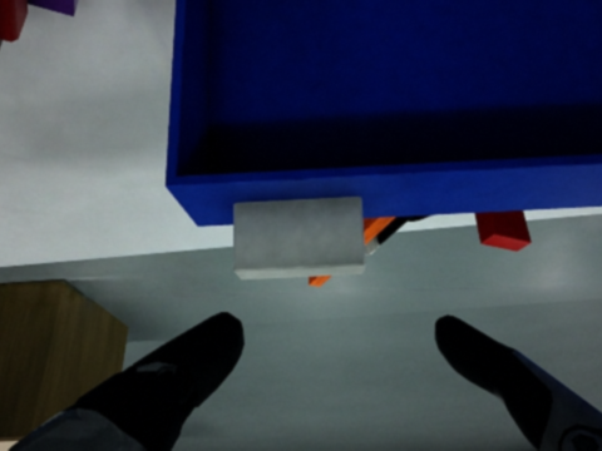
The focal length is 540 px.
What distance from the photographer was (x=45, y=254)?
25.47 inches

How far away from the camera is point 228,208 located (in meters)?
0.155

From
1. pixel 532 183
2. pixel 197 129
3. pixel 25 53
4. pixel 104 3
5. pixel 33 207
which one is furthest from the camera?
pixel 33 207

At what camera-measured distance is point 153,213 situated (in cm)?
56.8

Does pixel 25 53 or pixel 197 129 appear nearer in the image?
pixel 197 129

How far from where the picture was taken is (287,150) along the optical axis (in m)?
0.172

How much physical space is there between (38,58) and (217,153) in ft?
0.917

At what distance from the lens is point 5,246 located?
62.6 centimetres

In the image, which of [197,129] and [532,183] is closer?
[532,183]

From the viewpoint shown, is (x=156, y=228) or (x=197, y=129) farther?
(x=156, y=228)

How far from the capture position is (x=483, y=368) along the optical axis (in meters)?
0.116

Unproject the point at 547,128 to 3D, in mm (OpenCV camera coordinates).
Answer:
(78, -31, 168)

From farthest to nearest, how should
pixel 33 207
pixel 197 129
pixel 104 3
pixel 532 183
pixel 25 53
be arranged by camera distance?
1. pixel 33 207
2. pixel 25 53
3. pixel 104 3
4. pixel 197 129
5. pixel 532 183

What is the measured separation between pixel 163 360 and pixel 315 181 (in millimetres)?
57

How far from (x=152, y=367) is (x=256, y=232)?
48mm

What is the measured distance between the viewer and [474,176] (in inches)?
5.40

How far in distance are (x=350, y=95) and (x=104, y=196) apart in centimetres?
41.8

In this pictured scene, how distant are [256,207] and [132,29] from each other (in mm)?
267

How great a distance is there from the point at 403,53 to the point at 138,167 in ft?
1.199

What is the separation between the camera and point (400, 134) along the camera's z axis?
171 mm

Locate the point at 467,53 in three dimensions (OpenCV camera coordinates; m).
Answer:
(0.056, -0.058, 0.179)

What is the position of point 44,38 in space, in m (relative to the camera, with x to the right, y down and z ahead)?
(-0.174, -0.127, 0.369)

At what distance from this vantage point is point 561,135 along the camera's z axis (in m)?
0.167
